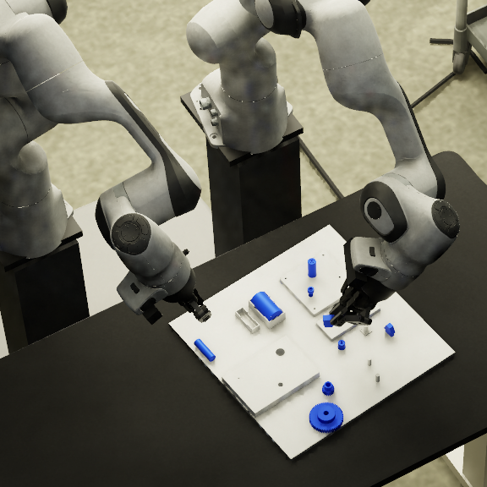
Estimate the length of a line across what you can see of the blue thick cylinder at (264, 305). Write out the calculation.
Real size ≈ 6.0 cm
Endpoints: (254, 295), (276, 317)
Size in the image = √((276 − 254)² + (317 − 295)²) = 31 px
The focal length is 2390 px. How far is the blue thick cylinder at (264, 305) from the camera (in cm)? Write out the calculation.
Distance from the camera = focal length × real size / size in the image = 2390 × 6.0 / 31 = 462.6 cm
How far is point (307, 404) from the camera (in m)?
4.394
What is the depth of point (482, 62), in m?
5.980
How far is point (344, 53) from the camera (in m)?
4.128
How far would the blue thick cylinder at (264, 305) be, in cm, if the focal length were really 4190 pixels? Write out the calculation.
Distance from the camera = focal length × real size / size in the image = 4190 × 6.0 / 31 = 811.0 cm
